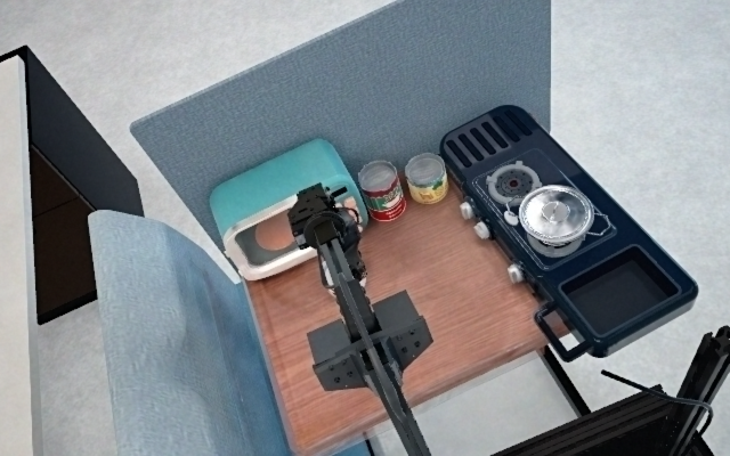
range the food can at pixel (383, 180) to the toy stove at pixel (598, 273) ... 35.5 cm
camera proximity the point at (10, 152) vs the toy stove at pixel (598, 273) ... the toy stove at pixel (598, 273)
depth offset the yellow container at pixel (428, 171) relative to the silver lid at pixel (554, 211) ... 16.8 cm
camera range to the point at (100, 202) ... 186.8 cm
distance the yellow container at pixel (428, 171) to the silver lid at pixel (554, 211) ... 24.2 cm
